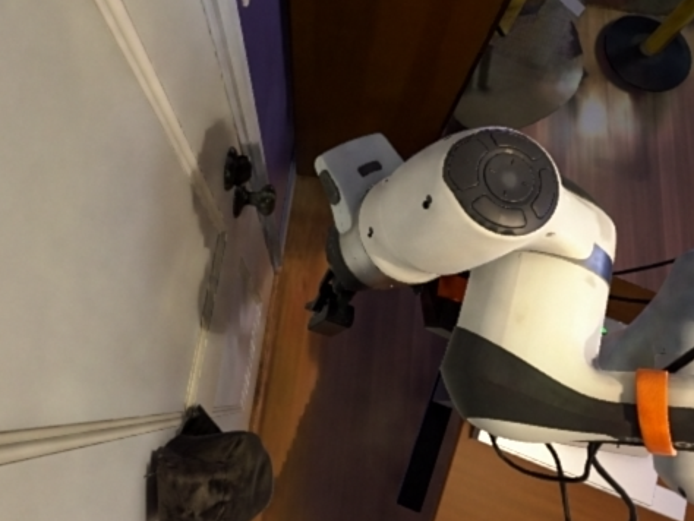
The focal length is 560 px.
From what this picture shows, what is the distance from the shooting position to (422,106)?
4.396ft

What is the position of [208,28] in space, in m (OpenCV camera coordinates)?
(-0.145, -0.245, 0.578)

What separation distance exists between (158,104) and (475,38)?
77.8 cm

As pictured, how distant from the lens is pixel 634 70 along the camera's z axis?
2030 millimetres

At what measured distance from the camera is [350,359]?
1750mm

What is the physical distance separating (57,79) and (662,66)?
2.280 m

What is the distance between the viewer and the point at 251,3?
2.572 feet

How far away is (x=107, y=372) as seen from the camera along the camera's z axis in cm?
47.4

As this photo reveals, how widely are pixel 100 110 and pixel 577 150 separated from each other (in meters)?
1.902

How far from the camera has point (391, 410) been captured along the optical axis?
1723 mm

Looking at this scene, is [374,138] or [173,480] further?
[173,480]

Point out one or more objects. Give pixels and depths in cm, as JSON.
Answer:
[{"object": "brown hat", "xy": [208, 493], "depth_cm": 58.7}, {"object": "barrier post", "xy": [650, 44], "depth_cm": 201.2}]

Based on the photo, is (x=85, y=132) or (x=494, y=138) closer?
(x=494, y=138)

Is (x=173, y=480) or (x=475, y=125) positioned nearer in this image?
(x=173, y=480)

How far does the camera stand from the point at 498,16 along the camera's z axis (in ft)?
3.299

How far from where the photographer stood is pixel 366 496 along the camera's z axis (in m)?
1.665

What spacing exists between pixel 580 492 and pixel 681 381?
0.667m

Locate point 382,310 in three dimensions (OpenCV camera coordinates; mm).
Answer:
(116, 156, 1790)
